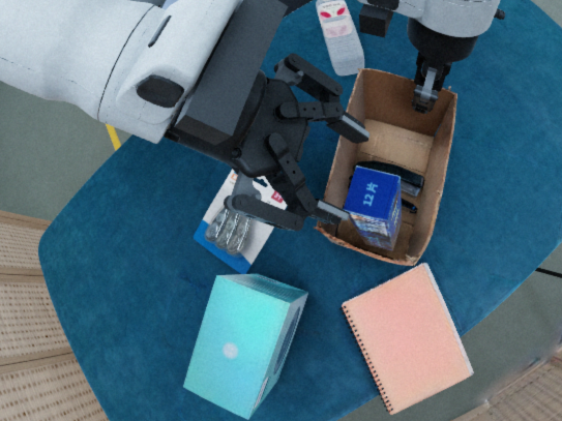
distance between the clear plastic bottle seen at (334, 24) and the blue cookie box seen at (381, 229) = 0.403 m
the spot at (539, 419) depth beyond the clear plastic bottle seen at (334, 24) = 0.113 m
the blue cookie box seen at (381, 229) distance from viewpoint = 0.334 m
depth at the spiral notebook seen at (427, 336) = 0.435 m
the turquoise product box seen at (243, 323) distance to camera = 0.362 m
